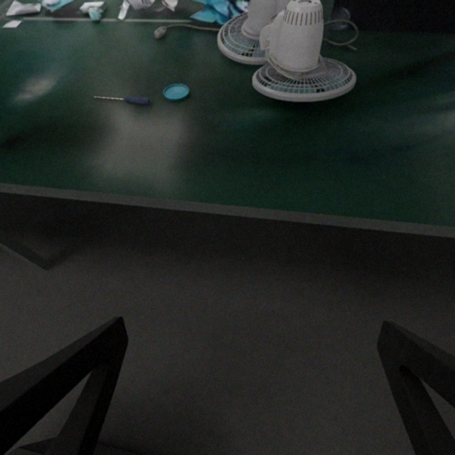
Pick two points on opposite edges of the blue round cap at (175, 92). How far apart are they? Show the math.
Real size: about 5.9 cm
Endpoints: (163, 92), (188, 92)
Apparent size = 188 - 163 = 25 px
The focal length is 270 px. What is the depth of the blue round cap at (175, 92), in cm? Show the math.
Distance from the camera = focal length * real size / apparent size = 270 * 5.9 / 25 = 63.7 cm
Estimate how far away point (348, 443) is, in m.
0.871
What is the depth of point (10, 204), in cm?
143.5
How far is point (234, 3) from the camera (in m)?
0.791
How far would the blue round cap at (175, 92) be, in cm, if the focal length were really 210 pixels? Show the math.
Distance from the camera = focal length * real size / apparent size = 210 * 5.9 / 25 = 49.6 cm
